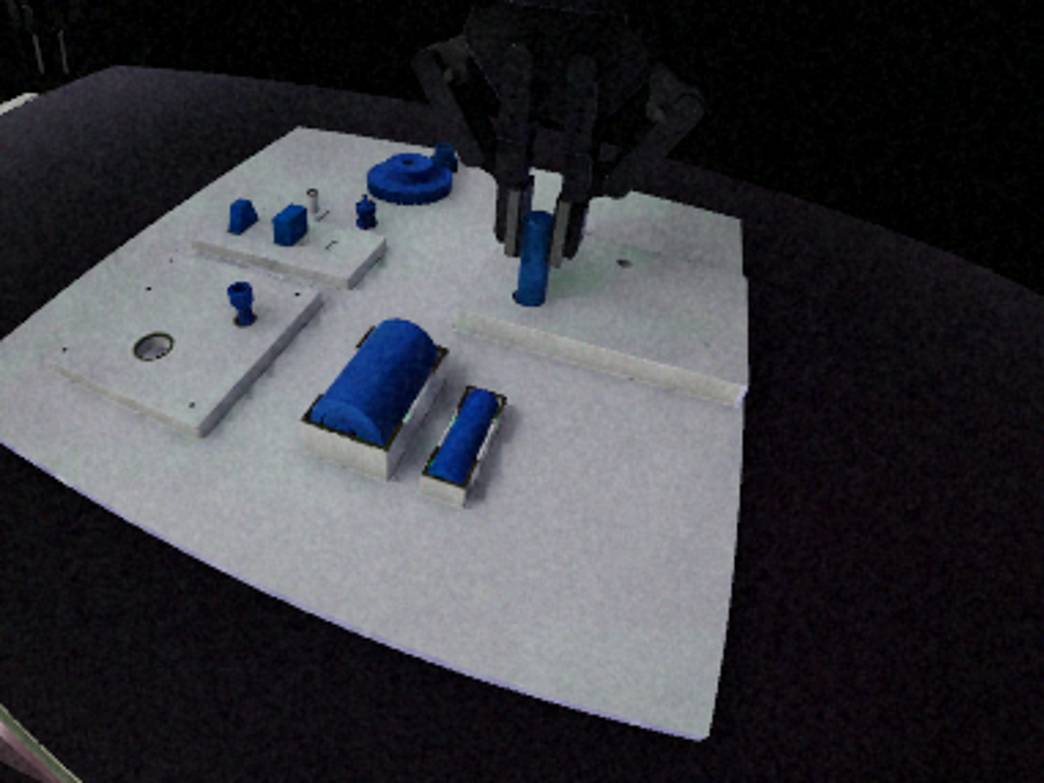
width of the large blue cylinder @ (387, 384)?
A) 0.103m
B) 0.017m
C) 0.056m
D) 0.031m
D

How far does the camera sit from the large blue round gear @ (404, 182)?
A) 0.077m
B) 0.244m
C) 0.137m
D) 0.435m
D

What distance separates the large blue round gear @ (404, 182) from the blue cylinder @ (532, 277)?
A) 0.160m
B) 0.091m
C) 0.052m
A

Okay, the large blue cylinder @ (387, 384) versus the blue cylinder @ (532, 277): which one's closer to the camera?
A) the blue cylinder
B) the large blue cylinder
B

